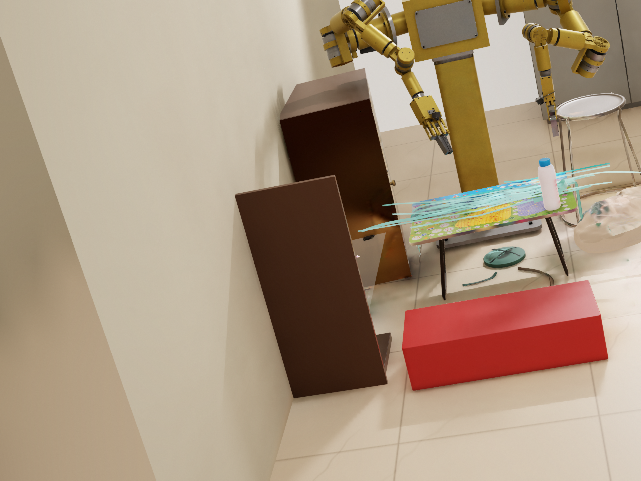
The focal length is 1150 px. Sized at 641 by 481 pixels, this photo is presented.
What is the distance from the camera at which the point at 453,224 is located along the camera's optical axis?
13.895 ft

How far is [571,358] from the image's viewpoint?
3.672m

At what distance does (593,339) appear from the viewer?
3.638m

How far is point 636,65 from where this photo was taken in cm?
576.7

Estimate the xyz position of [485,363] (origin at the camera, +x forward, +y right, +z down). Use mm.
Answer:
(3711, 534, 398)

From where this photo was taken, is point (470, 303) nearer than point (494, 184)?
Yes

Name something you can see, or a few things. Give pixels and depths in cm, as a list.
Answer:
- white plastic bottle (551, 188): 408.3 cm
- cabinet (390, 184): 454.4 cm
- green disc (513, 254): 454.0 cm
- metal stool (599, 103): 460.9 cm

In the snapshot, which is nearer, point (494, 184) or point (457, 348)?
point (457, 348)

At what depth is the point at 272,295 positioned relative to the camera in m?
3.789

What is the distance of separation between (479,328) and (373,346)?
36.0 cm

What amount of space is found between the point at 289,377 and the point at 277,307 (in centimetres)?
26.5

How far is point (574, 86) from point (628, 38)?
13.82 inches

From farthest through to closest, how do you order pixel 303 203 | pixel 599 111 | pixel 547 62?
pixel 599 111, pixel 547 62, pixel 303 203

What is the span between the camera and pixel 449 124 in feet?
15.491

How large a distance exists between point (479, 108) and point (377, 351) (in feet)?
4.381

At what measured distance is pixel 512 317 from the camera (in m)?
3.733

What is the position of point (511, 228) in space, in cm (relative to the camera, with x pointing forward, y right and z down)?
(475.9, 79.1, -4.9)

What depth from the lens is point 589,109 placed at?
4.568m
